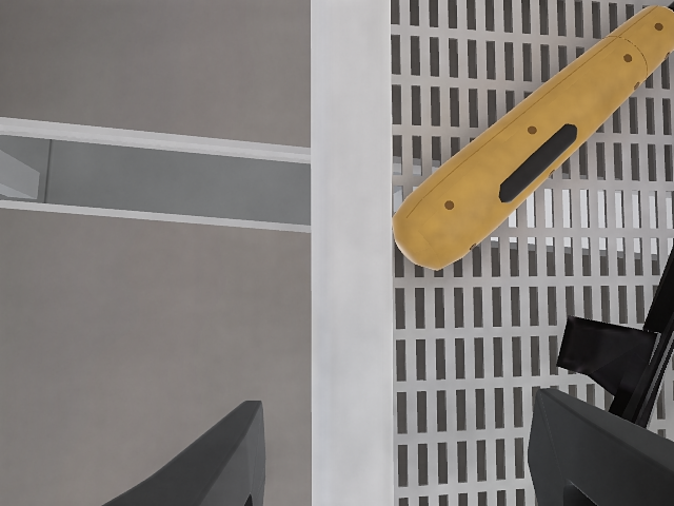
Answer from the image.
In this image, the depth of point column 612, row 292 is roughly 23.4 cm.
In this image, point column 412, row 413 is behind point column 204, row 453 by roughly 14.7 cm.
Seen from the camera, the white basket at column 353, row 454 lies at a depth of 10.5 cm.
The 3D distance between the white basket at column 353, row 454 and point column 464, row 216 comes to 11.0 cm.
